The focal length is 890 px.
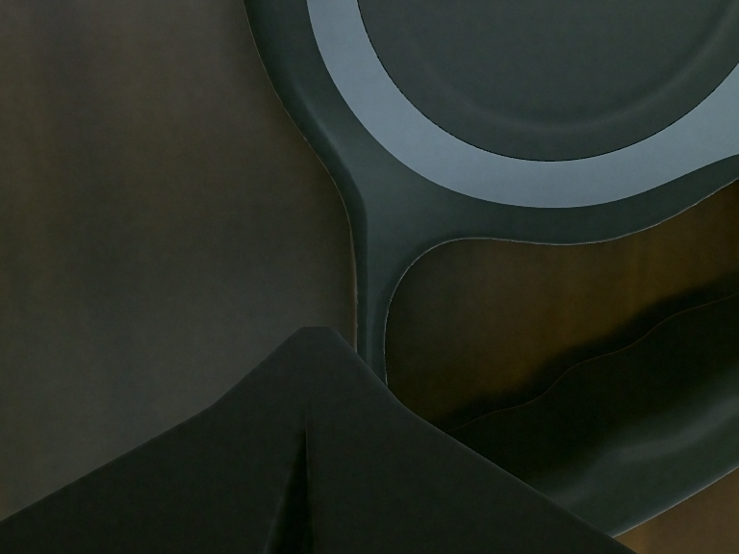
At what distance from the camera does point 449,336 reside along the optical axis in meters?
0.181

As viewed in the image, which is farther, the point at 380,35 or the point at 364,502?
the point at 380,35

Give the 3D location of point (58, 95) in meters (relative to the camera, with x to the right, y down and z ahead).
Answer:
(-0.056, -0.032, 0.158)

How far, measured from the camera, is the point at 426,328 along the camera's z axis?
0.180 meters

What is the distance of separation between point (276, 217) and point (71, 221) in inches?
1.53

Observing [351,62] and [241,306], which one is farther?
[241,306]

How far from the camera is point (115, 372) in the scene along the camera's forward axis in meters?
0.180

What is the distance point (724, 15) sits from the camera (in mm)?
119

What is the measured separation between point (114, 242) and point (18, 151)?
24 millimetres

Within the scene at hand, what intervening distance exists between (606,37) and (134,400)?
0.385 ft

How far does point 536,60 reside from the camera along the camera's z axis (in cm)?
12.0

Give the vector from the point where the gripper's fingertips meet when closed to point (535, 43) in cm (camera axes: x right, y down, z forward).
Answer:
(2.8, -4.2, 1.7)

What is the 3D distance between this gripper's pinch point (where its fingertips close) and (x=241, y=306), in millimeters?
77

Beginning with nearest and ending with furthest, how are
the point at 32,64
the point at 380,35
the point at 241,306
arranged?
the point at 380,35
the point at 32,64
the point at 241,306

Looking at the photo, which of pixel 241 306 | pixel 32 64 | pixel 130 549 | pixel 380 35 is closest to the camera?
pixel 130 549

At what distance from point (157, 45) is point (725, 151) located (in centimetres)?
9.4

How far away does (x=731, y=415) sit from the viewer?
150 millimetres

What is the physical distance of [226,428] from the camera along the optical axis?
59mm

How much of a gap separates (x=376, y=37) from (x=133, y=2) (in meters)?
0.056

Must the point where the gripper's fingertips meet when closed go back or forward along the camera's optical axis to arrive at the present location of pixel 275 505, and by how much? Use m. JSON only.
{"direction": "back", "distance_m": 0.055}

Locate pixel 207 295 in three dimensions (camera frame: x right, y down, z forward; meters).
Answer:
(-0.032, 0.004, 0.175)

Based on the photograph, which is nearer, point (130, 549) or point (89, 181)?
point (130, 549)

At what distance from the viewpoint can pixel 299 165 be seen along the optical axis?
165mm

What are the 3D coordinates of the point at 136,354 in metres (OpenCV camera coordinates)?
(-0.047, 0.016, 0.179)

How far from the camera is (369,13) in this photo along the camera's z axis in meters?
0.117

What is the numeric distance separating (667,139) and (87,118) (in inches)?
3.90

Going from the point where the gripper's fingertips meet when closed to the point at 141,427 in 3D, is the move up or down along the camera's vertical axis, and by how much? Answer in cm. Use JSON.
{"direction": "down", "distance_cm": 2.0}
